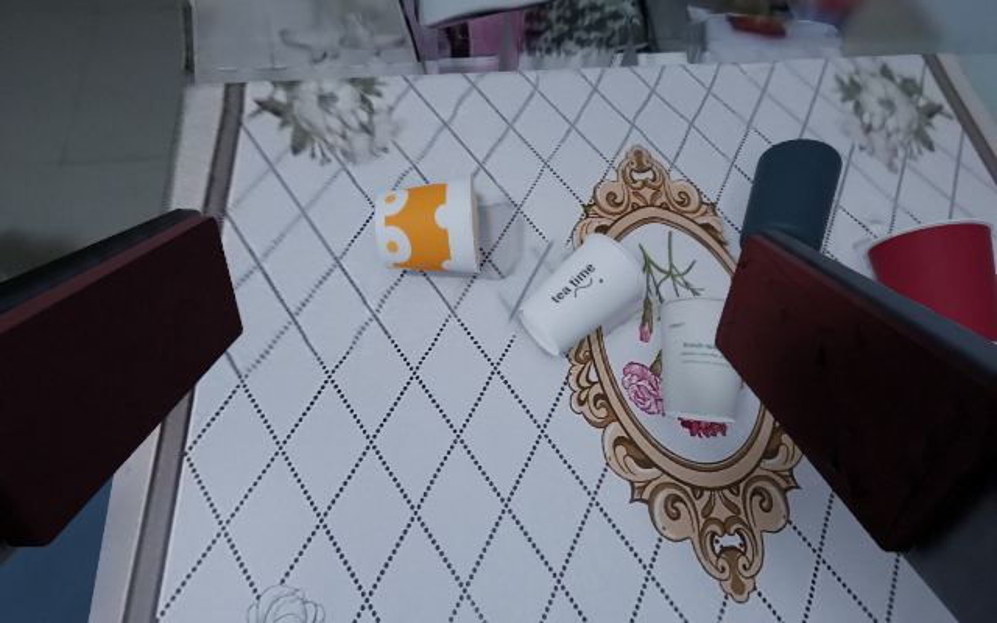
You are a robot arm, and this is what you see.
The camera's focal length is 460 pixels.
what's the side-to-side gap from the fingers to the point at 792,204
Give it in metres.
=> 0.265 m right.
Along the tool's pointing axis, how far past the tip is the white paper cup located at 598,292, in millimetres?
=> Around 253 mm.
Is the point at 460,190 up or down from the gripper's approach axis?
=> Down.
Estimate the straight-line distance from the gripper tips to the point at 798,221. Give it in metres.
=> Around 0.414 m.
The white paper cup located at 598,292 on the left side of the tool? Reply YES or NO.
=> NO.
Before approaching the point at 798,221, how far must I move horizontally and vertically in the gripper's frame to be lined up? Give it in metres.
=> 0.265 m right, 0.084 m down.
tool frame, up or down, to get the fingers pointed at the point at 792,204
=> Down.
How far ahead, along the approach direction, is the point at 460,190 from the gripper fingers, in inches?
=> Around 11.6 in.
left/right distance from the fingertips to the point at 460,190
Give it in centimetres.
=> 2.0 cm left.
